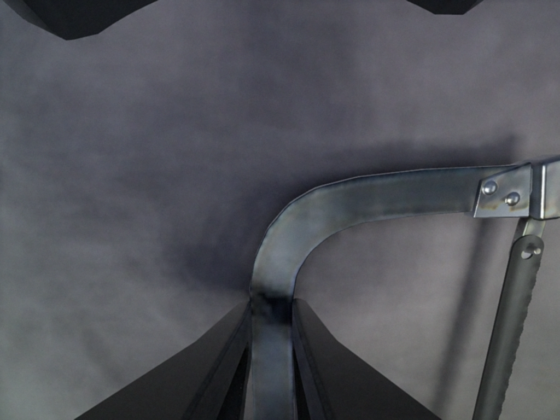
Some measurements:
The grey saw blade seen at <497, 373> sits 9.1 cm from the camera.
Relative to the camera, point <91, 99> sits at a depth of 8.0 cm.
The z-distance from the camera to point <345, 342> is 11.4 cm.
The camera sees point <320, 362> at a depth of 4.6 cm.
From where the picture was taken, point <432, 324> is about 11.2 cm away.
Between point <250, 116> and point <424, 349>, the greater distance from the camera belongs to point <424, 349>.
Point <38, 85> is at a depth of 7.9 cm.
